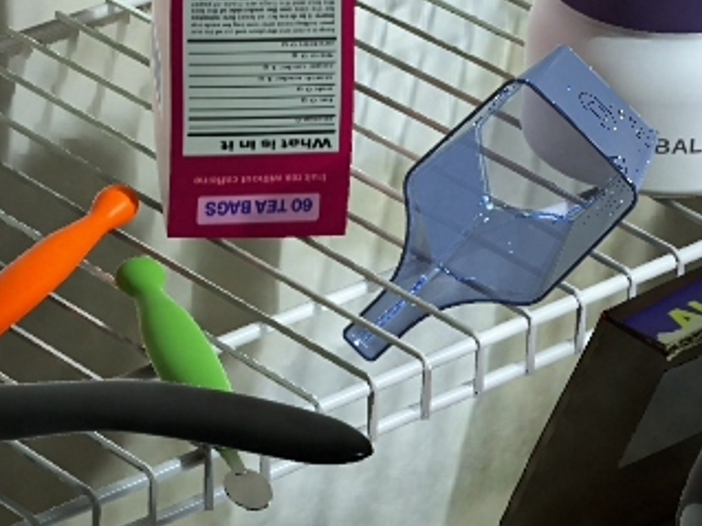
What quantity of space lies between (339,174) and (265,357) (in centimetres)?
39.2

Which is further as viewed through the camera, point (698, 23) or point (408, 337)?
point (408, 337)

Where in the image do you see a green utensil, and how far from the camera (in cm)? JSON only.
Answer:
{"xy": [159, 315], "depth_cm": 198.5}

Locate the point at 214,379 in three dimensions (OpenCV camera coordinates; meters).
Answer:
(-0.047, 0.040, 1.948)

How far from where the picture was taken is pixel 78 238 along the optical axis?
203.5 cm

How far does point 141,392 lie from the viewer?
187.6 centimetres

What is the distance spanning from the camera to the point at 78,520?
7.872 feet

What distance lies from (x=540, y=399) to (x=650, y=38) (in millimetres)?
521

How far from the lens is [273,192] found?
2.06 m

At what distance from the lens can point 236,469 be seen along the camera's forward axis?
1.91m

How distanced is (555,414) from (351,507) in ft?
2.19

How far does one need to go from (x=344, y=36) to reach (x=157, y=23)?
0.272 feet

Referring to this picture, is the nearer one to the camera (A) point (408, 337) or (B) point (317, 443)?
(B) point (317, 443)

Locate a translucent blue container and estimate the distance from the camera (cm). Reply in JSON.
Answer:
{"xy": [494, 247], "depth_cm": 206.6}

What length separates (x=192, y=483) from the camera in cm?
244.0

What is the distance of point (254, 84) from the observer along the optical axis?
6.687 feet

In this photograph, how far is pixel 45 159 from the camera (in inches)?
90.72

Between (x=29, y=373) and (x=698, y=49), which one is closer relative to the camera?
(x=698, y=49)

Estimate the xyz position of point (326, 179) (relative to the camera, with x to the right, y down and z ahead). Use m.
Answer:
(-0.009, -0.030, 2.058)
